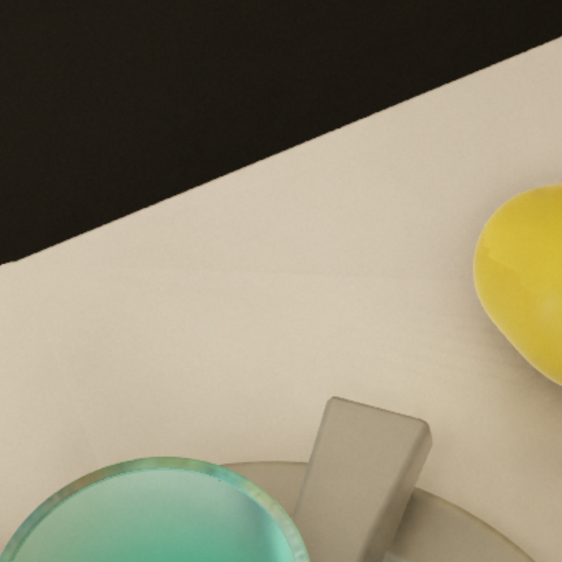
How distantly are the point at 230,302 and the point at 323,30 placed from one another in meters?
0.651

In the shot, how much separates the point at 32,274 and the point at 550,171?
9.7 centimetres

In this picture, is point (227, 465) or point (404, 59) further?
point (404, 59)

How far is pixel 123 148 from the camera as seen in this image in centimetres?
122.6

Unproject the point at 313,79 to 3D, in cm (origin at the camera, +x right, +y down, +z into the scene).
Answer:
(1.2, -7.5, 122.8)

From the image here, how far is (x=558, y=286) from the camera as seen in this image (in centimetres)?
54.9

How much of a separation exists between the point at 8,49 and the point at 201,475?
78.7 centimetres

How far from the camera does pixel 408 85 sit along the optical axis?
1220 millimetres

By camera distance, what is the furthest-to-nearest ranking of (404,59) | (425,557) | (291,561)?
(404,59) → (425,557) → (291,561)

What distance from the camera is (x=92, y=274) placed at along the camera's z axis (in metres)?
0.604

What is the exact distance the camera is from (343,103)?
1.221 meters

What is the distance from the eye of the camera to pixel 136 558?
50.4 centimetres

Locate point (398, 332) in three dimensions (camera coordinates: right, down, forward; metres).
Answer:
(0.021, 0.009, 0.588)

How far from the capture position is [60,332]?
599mm

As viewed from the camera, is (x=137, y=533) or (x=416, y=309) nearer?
(x=137, y=533)

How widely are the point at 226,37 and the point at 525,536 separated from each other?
69.8 centimetres

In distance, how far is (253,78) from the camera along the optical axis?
1233mm

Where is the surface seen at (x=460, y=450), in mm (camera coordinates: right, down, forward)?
(31, 30, 573)

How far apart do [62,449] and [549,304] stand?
9.5cm

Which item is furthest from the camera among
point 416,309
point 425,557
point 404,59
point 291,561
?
point 404,59

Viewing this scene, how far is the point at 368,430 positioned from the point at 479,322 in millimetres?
45

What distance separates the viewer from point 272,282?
23.52 inches

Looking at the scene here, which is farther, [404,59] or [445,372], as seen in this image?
[404,59]
